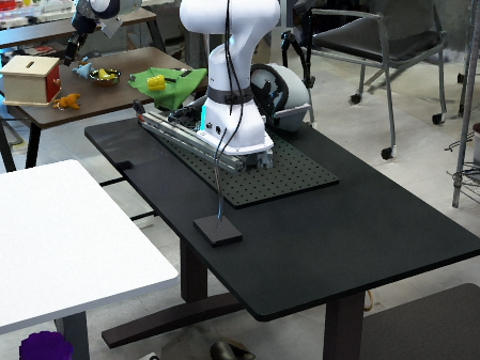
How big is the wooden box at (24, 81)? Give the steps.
Real size ≈ 17.5 cm
Endpoints: (3, 81), (60, 81)
Size in pixels = 60 - 3 = 57 px
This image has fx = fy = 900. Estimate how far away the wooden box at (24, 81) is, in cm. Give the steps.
Depth = focal length * real size / size in pixels = 900 * 17.5 / 57 = 276.3 cm
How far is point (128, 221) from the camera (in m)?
2.077
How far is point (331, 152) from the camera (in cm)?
246.0
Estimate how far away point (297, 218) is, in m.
2.129
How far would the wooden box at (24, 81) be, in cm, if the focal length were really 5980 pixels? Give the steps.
Depth = focal length * real size / size in pixels = 5980 * 17.5 / 57 = 1836.0 cm
